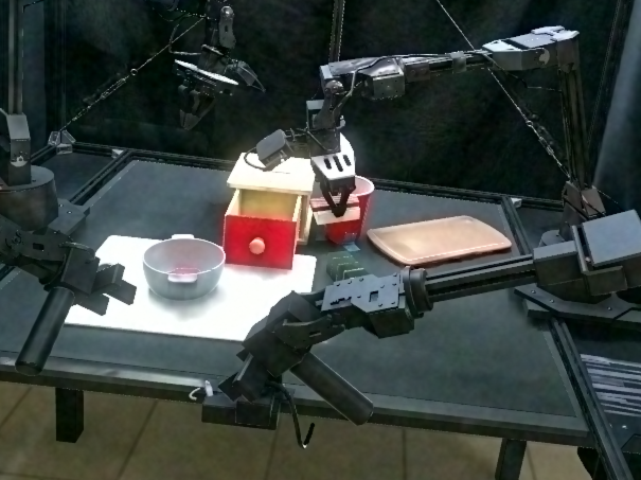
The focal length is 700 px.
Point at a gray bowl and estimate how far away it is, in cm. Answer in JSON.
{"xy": [195, 256], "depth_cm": 112.4}
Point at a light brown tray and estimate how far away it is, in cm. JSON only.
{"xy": [457, 230], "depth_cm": 141.7}
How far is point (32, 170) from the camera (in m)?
1.180
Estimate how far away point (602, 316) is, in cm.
109.4
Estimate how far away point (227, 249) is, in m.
1.147
